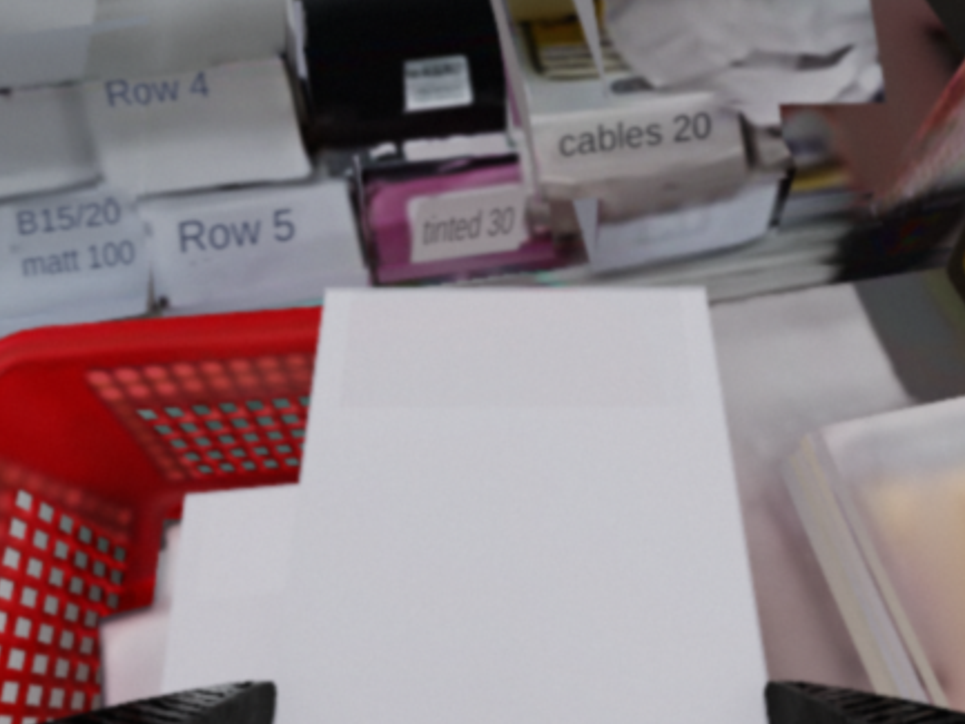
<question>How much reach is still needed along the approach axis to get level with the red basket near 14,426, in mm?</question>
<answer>50</answer>
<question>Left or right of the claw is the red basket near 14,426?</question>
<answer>left</answer>
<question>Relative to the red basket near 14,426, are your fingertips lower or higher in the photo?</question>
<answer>lower</answer>
